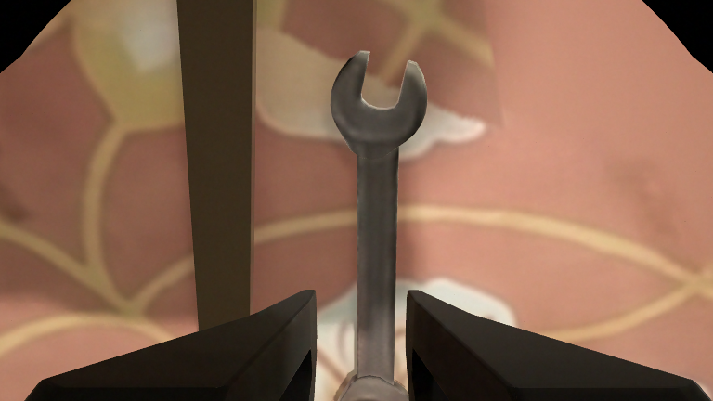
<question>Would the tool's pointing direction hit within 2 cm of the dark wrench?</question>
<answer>no</answer>
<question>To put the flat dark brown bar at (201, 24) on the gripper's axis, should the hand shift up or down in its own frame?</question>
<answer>up</answer>
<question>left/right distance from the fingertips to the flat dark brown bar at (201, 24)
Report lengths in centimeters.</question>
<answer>3.4 to the left</answer>
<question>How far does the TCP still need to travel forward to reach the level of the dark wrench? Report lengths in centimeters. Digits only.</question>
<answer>1.9</answer>
